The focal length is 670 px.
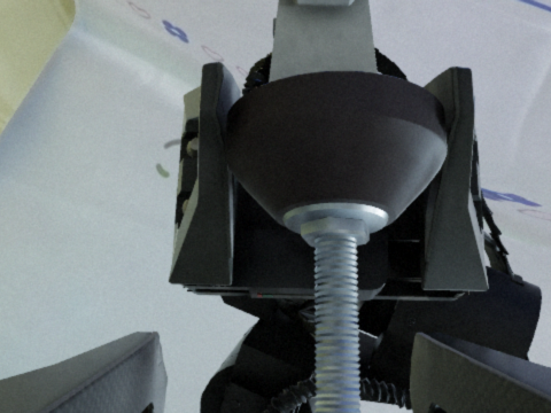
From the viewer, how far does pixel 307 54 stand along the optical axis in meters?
0.257

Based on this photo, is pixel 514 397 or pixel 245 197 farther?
pixel 245 197

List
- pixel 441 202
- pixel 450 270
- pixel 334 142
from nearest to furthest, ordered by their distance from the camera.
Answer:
pixel 334 142, pixel 441 202, pixel 450 270

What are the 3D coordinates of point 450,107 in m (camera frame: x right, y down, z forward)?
(0.041, -0.024, 0.159)

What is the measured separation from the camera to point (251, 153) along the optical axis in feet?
0.514

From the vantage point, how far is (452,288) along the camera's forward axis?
8.33 inches

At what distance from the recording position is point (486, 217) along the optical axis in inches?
12.36

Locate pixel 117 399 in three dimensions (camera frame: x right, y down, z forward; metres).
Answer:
(-0.020, 0.024, 0.084)

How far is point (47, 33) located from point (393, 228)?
2.181 feet

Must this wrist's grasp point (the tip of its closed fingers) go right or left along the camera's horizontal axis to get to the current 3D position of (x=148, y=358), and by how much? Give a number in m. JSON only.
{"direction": "left", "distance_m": 0.022}

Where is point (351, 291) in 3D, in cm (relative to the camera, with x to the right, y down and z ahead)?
(1.8, 2.0, 15.7)

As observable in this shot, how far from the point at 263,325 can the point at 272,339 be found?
12mm

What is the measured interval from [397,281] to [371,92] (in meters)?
0.107

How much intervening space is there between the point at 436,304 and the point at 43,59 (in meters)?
0.647

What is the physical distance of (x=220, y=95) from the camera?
0.161m

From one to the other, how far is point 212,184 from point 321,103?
4.4 centimetres

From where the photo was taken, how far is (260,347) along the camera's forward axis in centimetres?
30.6

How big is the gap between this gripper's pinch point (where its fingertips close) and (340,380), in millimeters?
33

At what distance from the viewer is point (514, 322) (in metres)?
0.289

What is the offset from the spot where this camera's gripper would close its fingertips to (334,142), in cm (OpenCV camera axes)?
(1.1, -4.3, 2.6)

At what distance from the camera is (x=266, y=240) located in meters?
0.225

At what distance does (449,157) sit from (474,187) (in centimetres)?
5.0

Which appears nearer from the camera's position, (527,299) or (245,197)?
(245,197)

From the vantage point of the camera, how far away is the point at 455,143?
16.2 cm

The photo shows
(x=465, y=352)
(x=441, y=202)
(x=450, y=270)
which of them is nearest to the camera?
(x=465, y=352)

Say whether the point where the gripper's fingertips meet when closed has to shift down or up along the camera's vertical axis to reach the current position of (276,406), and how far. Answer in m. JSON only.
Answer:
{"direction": "down", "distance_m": 0.057}

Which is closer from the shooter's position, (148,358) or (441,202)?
(148,358)
